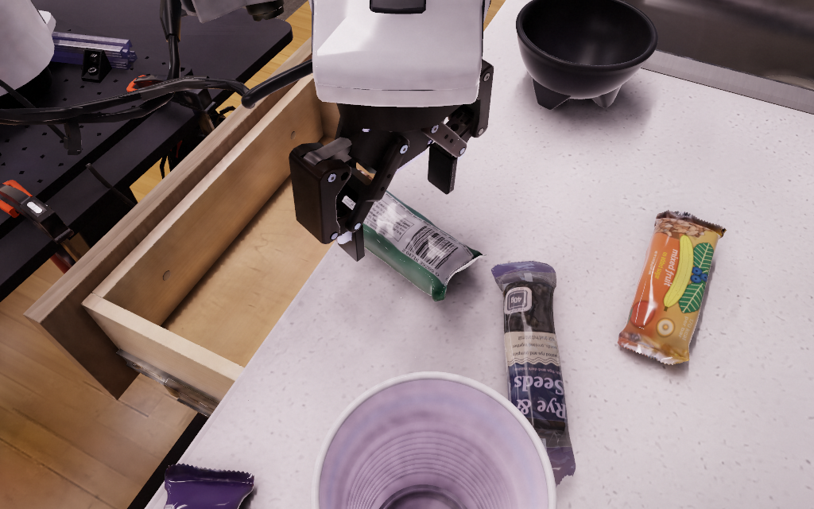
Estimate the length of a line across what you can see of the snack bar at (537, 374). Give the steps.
Actual span ~ 3.4 cm
Edges: (507, 378), (561, 371)
Apparent span = sqrt((561 - 507)**2 + (378 - 371)**2) = 54 px
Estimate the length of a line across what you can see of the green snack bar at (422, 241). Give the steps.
Actual span ~ 4.4 cm
Edges: (402, 275), (434, 224)
Apparent span = sqrt((434 - 402)**2 + (275 - 224)**2) = 60 px
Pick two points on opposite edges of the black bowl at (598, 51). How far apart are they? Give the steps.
Actual span ~ 10.8 cm
Edges: (520, 54), (651, 54)
Apparent span = 651 - 520 = 131 px
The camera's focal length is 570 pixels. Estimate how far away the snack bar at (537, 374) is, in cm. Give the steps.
Distance from the camera = focal length * actual span / apparent span = 570 * 3.4 / 54 = 35.9 cm
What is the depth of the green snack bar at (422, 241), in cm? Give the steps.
Distance from the camera = focal length * actual span / apparent span = 570 * 4.4 / 60 = 41.8 cm
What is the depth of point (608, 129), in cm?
51.4
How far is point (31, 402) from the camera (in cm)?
124.7
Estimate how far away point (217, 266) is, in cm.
60.8
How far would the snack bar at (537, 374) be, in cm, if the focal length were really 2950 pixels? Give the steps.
Distance from the camera = focal length * actual span / apparent span = 2950 * 3.4 / 54 = 185.7 cm
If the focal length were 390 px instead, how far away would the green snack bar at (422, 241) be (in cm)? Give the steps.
Distance from the camera = focal length * actual span / apparent span = 390 * 4.4 / 60 = 28.6 cm
